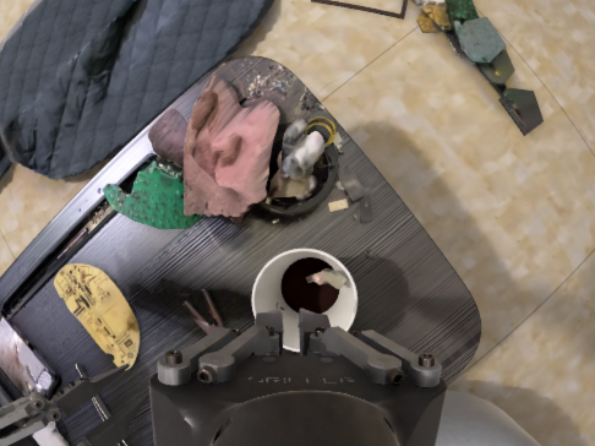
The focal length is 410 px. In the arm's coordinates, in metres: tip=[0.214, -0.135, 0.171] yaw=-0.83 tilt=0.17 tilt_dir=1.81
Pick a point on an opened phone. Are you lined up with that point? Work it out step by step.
Opened phone: pixel (18, 354)
Where the gripper would land: (305, 280)
Gap right in the picture ≈ -0.352 m
Gap up in the picture ≈ -0.124 m
Picture right, in the arm's axes = (cos(yaw), sin(yaw)) = (cos(-0.83), sin(-0.83)) = (0.675, -0.738)
Picture up, in the arm's axes = (-sin(yaw), cos(yaw)) = (0.738, 0.675)
Move = gap right · picture right + gap up · picture up = -0.352 · (0.675, -0.738) + (-0.124) · (0.738, 0.675) = (-0.329, 0.176) m
Target = tip + move = (0.214, -0.135) + (-0.329, 0.176) = (-0.115, 0.041) m
Length of the move = √((-0.329)² + 0.176²) = 0.373 m
Lined up (within 0.02 m)? 0.373 ≥ 0.02, so no
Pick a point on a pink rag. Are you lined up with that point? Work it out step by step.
Pink rag: pixel (233, 174)
Where the gripper would land: (305, 280)
Gap right in the picture ≈ -0.064 m
Gap up in the picture ≈ 0.092 m
Picture right, in the arm's axes = (cos(yaw), sin(yaw)) = (cos(-0.83), sin(-0.83)) = (0.675, -0.738)
Picture up, in the arm's axes = (-sin(yaw), cos(yaw)) = (0.738, 0.675)
Move = gap right · picture right + gap up · picture up = -0.064 · (0.675, -0.738) + 0.092 · (0.738, 0.675) = (0.025, 0.109) m
Target = tip + move = (0.214, -0.135) + (0.025, 0.109) = (0.239, -0.026) m
Length of the move = √(0.025² + 0.109²) = 0.112 m
Lined up (within 0.02 m)? 0.112 ≥ 0.02, so no
